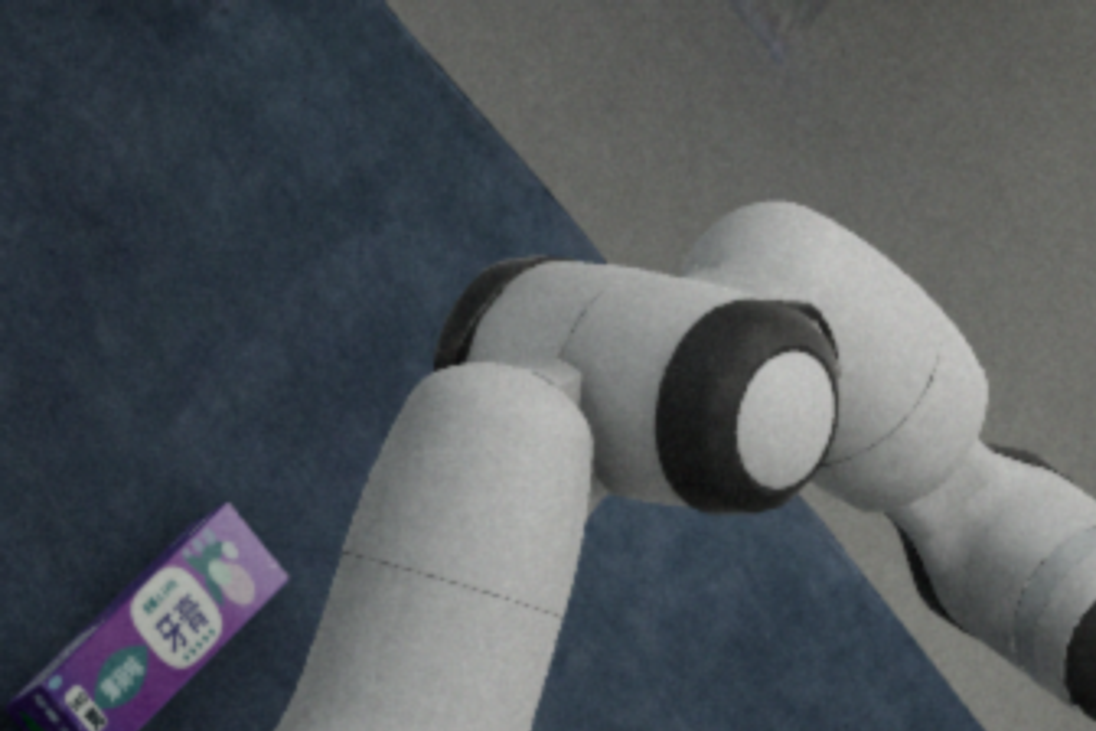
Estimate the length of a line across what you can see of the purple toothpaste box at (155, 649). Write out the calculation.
Real size ≈ 5.9 cm
Edges: (109, 603), (187, 681)
Size in pixels = √((187 − 109)² + (681 − 603)²) = 110 px
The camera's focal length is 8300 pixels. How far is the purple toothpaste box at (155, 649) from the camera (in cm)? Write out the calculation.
Distance from the camera = focal length × real size / size in pixels = 8300 × 5.9 / 110 = 445.2 cm
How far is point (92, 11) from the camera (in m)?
4.552
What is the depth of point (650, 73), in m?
5.920
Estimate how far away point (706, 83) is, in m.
5.955
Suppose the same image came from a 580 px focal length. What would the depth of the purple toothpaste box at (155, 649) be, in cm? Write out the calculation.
Distance from the camera = focal length × real size / size in pixels = 580 × 5.9 / 110 = 31.1 cm
